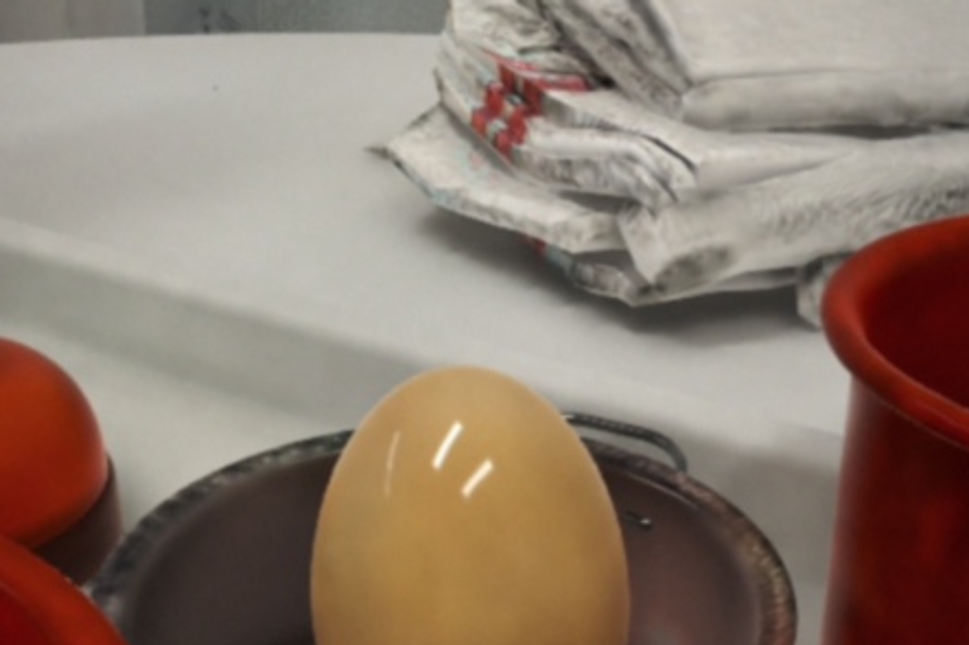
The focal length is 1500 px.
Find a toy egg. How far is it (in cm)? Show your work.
Pixel: (508, 523)
Edges: (310, 576), (627, 576)
Size in the image = 627 - 310 = 317 px
Actual size ≈ 4.3 cm
Depth = focal length * actual size / size in the image = 1500 * 4.3 / 317 = 20.3 cm
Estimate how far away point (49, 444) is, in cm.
27.3
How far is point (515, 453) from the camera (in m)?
0.195
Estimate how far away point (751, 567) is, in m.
0.217
